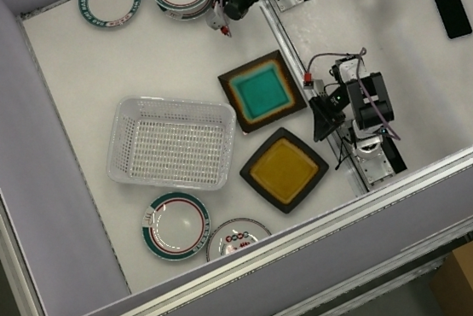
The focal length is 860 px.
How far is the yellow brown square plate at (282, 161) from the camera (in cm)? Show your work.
Physical size ~ 20.4 cm
Opposite edges: (261, 196), (307, 144)
Apparent size = sqrt((307 - 261)**2 + (196 - 144)**2) = 69 px
Depth = focal length * physical size / apparent size = 860 * 20.4 / 69 = 254.3 cm
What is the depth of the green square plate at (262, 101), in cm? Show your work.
Physical size ~ 20.7 cm
Opposite edges: (248, 62), (275, 121)
Apparent size = sqrt((275 - 248)**2 + (121 - 62)**2) = 65 px
Depth = focal length * physical size / apparent size = 860 * 20.7 / 65 = 273.9 cm
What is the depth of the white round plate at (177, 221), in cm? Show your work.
Physical size ~ 20.2 cm
Opposite edges: (175, 191), (175, 260)
Apparent size = 260 - 191 = 69 px
Depth = focal length * physical size / apparent size = 860 * 20.2 / 69 = 251.8 cm
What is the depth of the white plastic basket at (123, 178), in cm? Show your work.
Physical size ~ 36.2 cm
Opposite edges: (110, 137), (233, 148)
Apparent size = sqrt((233 - 110)**2 + (148 - 137)**2) = 123 px
Depth = focal length * physical size / apparent size = 860 * 36.2 / 123 = 253.1 cm
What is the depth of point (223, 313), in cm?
212.6
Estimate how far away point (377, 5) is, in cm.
265.4
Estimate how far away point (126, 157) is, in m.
2.544
